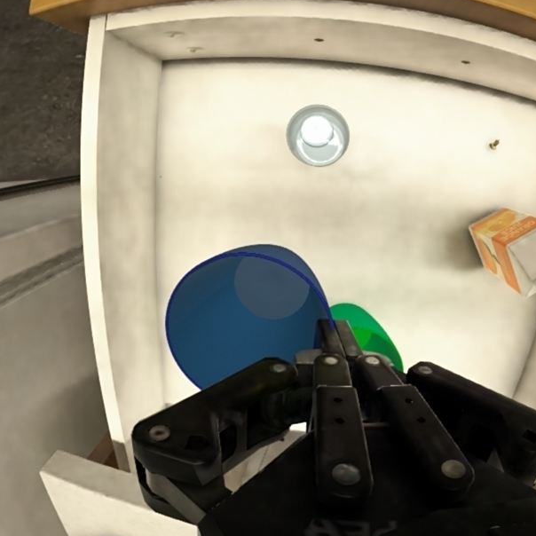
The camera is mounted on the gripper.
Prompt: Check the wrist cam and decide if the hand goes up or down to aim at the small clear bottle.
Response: up

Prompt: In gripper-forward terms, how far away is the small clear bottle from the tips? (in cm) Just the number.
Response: 3.0

